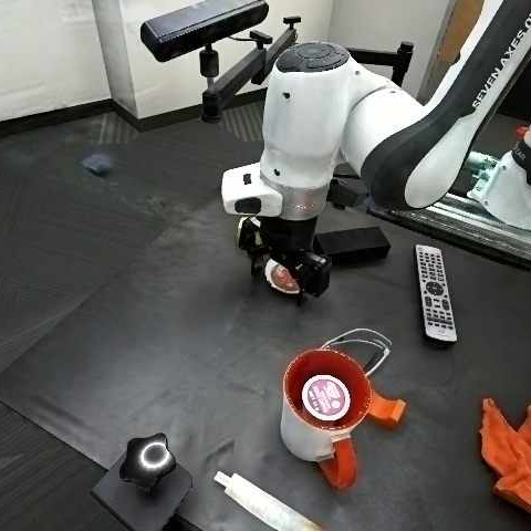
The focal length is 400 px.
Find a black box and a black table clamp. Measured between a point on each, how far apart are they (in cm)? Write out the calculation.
Black box: at (364, 241), depth: about 69.1 cm
Black table clamp: at (126, 491), depth: about 37.6 cm
Gap across the image: about 38.5 cm
Depth gap = 69.1 - 37.6 = 31.5 cm
Total distance = sqrt(gap across the image^2 + depth gap^2) = sqrt(38.5^2 + 31.5^2) = 49.7 cm
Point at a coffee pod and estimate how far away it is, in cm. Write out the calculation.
Location: (328, 402)
Opposite edges: (303, 401), (349, 401)
Size in the image = 349 - 303 = 46 px
Actual size: about 4.9 cm
Depth = focal length * actual size / size in the image = 400 * 4.9 / 46 = 42.6 cm
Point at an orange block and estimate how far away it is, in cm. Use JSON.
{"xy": [387, 410], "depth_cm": 49.0}
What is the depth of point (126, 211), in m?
2.000
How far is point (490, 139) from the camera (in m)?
1.183
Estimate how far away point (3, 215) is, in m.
1.889
